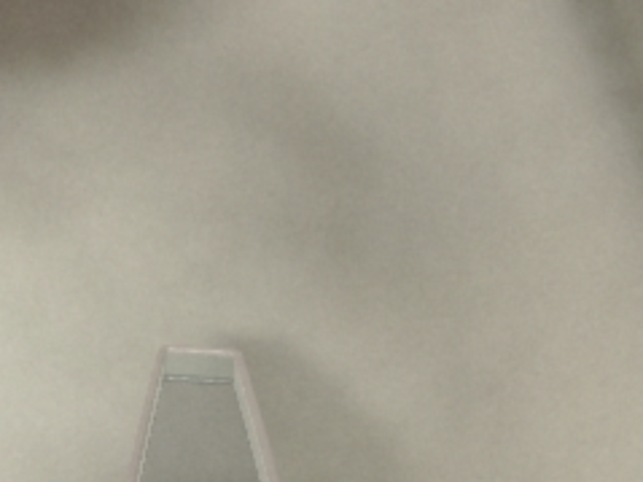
Measure the straight-line distance from the spot at (569, 251) to the spot at (445, 421). Answer in a sentence. Measured in 3D, the distance from the spot at (569, 251) to the spot at (445, 421) is 0.046 m.
I want to know how far the spot at (569, 251) is from the camera. Answer in a sentence. Along the camera's viewing axis, the spot at (569, 251) is 0.197 m out.
How far off is the spot at (633, 370) from whoever took this picture? Answer in a sentence. From where the picture was taken, the spot at (633, 370) is about 0.207 m away.
So how far away from us is the spot at (305, 149) in this picture? Answer in a sentence. The camera is separated from the spot at (305, 149) by 0.182 m.
How far back from the lens is the spot at (195, 232)? Answer in a sentence. The range from the camera to the spot at (195, 232) is 0.183 m.
how far away is the spot at (1, 154) from the camera in this shot
Answer in a sentence. In camera coordinates, the spot at (1, 154) has a depth of 0.172 m.
Work out how far the spot at (445, 421) is from the camera's viewpoint. Answer in a sentence. The camera is separated from the spot at (445, 421) by 0.203 m.
How far off is the spot at (1, 154) from the spot at (633, 370)? Answer in a sentence. A string stretched from the spot at (633, 370) to the spot at (1, 154) would measure 0.148 m.
